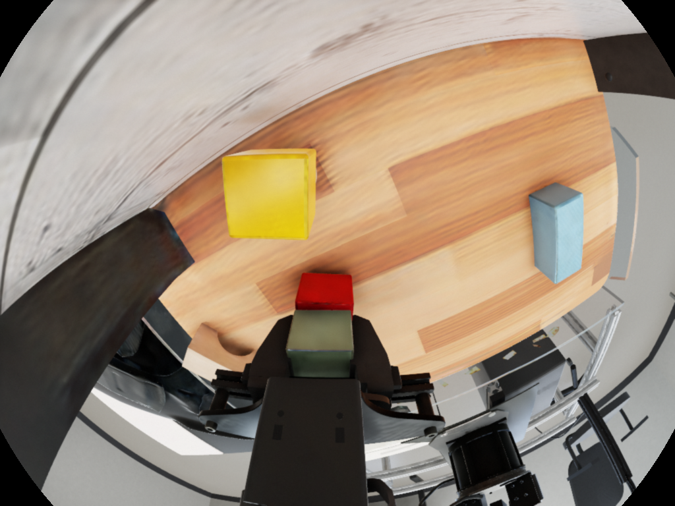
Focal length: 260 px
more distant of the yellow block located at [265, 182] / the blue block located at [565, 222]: the blue block
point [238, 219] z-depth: 85mm
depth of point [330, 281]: 148mm
